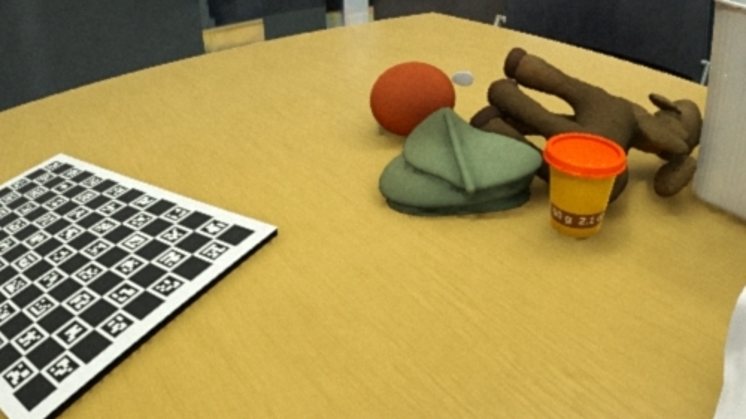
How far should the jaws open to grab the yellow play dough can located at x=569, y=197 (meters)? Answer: That'd be about 0.038 m.
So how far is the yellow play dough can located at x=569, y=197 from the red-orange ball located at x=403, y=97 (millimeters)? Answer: I get 191 mm.
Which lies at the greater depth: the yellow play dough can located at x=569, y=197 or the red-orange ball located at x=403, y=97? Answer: The red-orange ball lies farther out.
